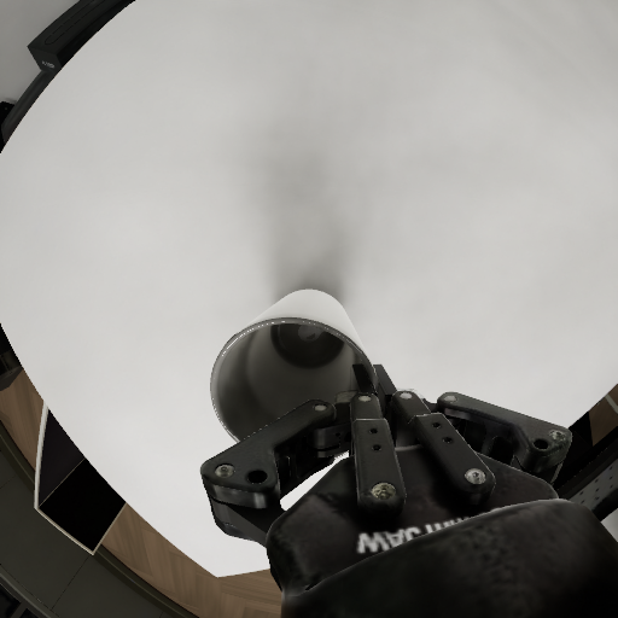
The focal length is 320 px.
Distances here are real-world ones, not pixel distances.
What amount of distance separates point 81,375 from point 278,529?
0.406m

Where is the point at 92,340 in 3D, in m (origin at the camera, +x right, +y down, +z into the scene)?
(-0.267, 0.039, 0.325)

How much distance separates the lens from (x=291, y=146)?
0.264 metres

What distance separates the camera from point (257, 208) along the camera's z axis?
0.279 metres

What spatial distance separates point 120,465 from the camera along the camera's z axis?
36.9 centimetres

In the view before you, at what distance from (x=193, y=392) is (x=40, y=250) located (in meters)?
0.282

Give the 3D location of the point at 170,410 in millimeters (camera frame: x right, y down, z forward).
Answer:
(-163, 121, 336)

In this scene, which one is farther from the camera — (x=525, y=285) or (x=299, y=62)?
(x=525, y=285)

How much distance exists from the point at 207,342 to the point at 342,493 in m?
0.264

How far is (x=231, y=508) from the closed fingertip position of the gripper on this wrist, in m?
0.110

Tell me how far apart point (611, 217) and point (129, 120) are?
570mm

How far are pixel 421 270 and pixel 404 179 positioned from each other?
87mm

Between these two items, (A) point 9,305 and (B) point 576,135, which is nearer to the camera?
(B) point 576,135

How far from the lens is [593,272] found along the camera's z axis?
26.3 cm

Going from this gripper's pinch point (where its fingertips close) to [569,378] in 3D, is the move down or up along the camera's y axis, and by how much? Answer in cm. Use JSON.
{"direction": "down", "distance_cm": 4.7}

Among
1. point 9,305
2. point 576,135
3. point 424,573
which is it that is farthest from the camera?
point 9,305

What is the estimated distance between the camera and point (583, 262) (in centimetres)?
26.2

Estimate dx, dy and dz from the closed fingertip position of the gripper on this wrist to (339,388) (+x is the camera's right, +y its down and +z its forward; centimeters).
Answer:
(-1.0, 1.5, 4.4)

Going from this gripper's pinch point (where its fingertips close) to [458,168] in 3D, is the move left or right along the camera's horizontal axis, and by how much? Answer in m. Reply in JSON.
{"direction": "right", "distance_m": 0.109}

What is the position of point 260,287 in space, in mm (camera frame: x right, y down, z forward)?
(-46, -20, 296)

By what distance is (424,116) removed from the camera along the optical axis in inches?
9.74

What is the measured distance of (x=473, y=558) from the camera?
29 mm

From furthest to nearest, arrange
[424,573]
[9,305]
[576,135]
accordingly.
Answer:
1. [9,305]
2. [576,135]
3. [424,573]

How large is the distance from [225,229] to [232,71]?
16.7 centimetres

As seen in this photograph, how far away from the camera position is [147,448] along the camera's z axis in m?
0.354

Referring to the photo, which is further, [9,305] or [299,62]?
[9,305]

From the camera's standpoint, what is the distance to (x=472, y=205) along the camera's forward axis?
26.3 cm
